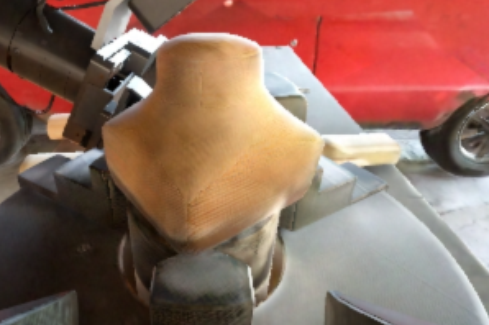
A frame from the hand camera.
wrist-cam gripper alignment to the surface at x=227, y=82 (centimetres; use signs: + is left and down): (-0.7, -5.6)
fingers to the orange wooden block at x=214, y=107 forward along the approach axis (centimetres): 0.9
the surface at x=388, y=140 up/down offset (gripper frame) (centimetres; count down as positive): -1.9
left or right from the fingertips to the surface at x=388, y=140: right
